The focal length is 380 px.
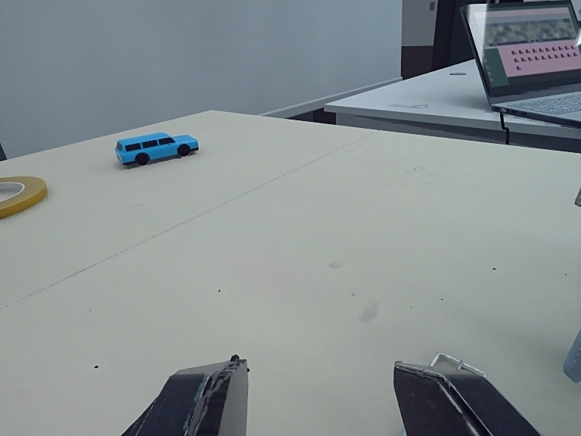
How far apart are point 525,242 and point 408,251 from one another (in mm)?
87

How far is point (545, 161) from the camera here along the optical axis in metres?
0.435

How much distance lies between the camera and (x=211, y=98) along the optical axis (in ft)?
3.260

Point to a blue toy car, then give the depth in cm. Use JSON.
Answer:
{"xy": [128, 154], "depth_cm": 48.6}

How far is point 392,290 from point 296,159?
28.1 cm

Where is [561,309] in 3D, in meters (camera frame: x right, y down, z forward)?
(0.155, 0.052, 0.220)

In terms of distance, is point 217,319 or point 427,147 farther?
point 427,147

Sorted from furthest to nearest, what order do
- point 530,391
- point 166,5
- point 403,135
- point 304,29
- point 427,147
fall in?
point 304,29 > point 166,5 > point 403,135 > point 427,147 > point 530,391

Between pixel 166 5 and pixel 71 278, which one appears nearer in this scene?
pixel 71 278

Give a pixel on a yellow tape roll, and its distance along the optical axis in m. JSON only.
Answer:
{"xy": [28, 185], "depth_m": 0.426}

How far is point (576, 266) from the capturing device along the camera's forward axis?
0.255 meters

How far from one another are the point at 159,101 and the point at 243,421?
919 mm

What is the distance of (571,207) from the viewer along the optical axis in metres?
0.332

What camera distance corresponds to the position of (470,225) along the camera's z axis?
31.3cm

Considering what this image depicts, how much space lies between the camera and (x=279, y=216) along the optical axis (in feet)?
1.134

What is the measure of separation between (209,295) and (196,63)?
0.827 meters

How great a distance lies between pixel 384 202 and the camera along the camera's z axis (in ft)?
1.184

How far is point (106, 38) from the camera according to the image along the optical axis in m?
0.772

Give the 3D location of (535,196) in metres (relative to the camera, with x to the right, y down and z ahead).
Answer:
(0.227, -0.020, 0.355)
